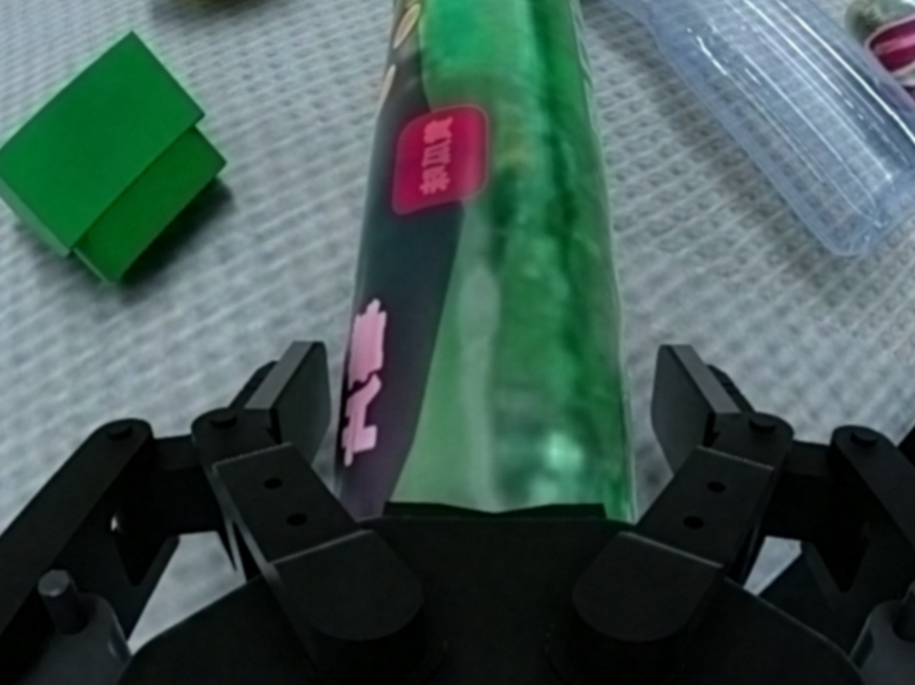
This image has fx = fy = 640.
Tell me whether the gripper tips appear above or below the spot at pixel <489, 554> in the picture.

above

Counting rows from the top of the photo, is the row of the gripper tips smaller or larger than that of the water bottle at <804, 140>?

larger

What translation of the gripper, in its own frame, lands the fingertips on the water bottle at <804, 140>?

98 millimetres to the right / 57 millimetres up / 48 millimetres forward

